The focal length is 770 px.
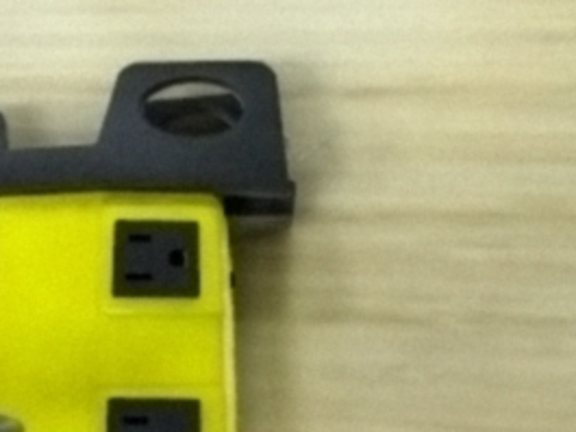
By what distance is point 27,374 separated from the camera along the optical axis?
0.23m

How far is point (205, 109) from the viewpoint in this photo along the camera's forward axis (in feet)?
1.00

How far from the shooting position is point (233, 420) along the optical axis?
26.2cm

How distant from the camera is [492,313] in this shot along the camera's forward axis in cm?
28.6

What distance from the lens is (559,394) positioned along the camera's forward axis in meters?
0.28

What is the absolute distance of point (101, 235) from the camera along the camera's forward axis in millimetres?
248

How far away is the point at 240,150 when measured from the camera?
10.45 inches

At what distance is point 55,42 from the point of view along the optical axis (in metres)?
0.33
